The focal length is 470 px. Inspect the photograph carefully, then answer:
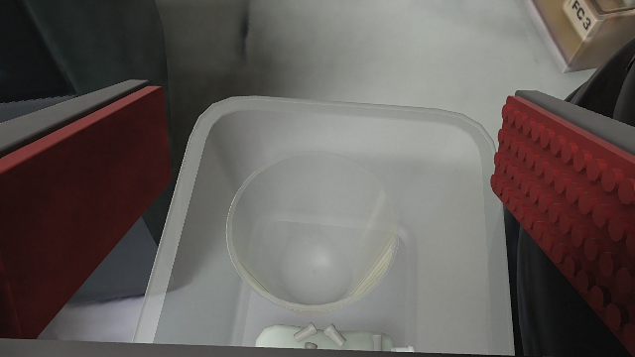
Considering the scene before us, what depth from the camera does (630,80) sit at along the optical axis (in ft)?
0.53

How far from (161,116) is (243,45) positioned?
226 mm

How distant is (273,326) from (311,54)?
17.5cm

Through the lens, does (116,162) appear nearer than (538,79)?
Yes

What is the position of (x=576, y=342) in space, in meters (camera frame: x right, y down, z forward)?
(0.076, 0.048, 0.139)

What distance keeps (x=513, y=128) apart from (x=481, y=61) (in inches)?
9.00

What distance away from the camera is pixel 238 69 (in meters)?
0.30

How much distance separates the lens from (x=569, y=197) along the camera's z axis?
7.1 cm

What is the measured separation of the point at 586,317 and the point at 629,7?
0.675 ft

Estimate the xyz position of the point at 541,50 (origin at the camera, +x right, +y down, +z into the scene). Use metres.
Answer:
(0.146, -0.084, 0.309)

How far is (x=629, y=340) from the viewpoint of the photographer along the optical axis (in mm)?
56

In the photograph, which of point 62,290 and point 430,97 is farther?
point 430,97

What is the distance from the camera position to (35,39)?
128 mm

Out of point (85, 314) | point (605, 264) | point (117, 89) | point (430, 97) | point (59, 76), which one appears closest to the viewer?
point (605, 264)

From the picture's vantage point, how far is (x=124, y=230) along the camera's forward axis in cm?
8.2

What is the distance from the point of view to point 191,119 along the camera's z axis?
0.931 ft

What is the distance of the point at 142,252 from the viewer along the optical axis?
8.06 inches
